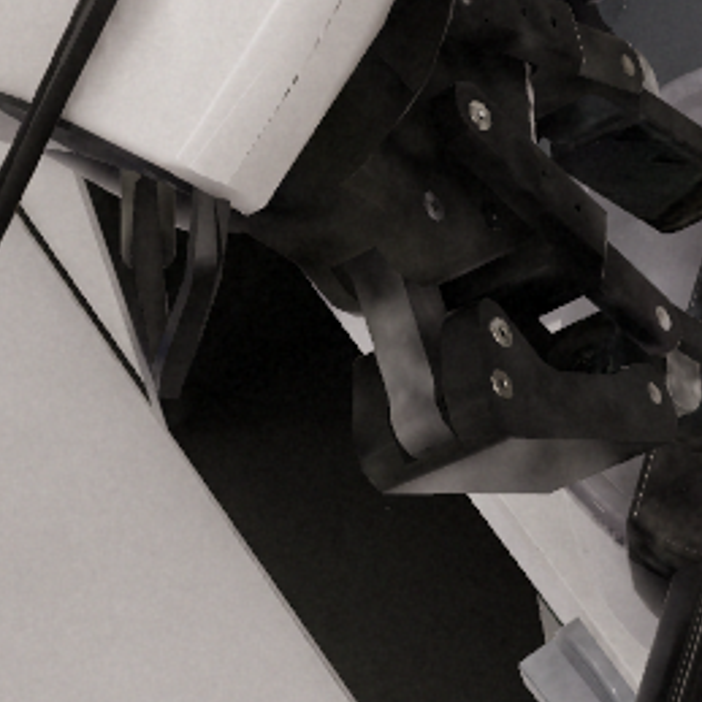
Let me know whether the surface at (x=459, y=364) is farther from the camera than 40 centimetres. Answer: yes
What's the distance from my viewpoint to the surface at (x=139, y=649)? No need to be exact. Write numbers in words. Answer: one hundred forty-three centimetres
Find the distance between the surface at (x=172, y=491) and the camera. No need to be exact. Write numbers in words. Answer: one hundred forty-six centimetres
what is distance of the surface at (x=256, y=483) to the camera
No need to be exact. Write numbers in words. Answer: one hundred thirty-seven centimetres
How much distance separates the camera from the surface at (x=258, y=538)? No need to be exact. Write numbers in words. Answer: one hundred thirty-six centimetres
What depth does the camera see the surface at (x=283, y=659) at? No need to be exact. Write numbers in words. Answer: one hundred forty-two centimetres
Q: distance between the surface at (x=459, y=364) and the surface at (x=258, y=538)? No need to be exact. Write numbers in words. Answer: seventy-six centimetres
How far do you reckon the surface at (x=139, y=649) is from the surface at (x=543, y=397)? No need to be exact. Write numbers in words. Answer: eighty-four centimetres
